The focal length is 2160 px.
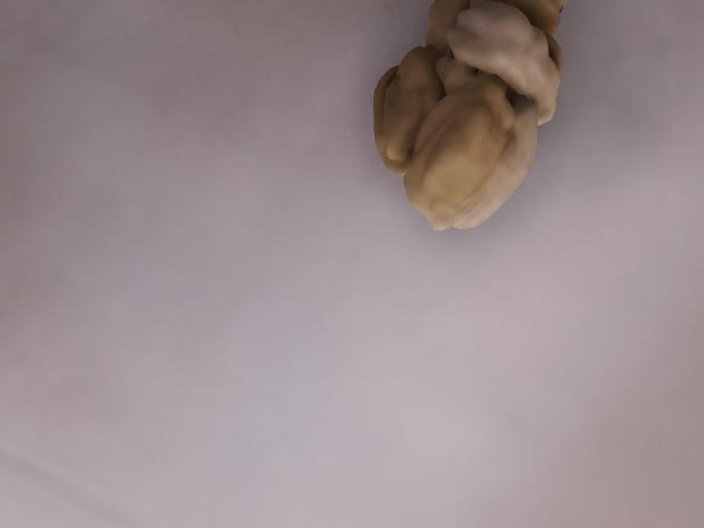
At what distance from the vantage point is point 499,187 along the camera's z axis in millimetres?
712

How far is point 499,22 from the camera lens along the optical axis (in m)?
0.716

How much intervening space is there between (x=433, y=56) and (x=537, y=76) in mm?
45

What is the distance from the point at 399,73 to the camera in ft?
2.459

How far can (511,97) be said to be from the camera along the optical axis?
0.719 meters

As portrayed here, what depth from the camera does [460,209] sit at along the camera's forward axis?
2.340 feet

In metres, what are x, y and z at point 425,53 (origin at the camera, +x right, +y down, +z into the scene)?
(0.025, -0.073, 0.743)

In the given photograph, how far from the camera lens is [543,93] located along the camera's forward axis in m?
0.717

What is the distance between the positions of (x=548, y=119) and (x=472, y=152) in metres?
0.038

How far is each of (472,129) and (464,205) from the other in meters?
0.026

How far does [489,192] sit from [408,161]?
0.036m

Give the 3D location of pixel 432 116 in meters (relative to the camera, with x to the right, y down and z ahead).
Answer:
(0.027, -0.049, 0.720)

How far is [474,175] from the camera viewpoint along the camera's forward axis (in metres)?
0.707

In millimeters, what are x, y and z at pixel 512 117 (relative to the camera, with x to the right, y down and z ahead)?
(53, -48, 711)

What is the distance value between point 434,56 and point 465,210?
2.44 inches

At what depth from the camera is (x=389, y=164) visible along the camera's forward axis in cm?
74.0

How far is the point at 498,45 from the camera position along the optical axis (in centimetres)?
71.3

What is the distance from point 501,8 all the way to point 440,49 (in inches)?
1.30
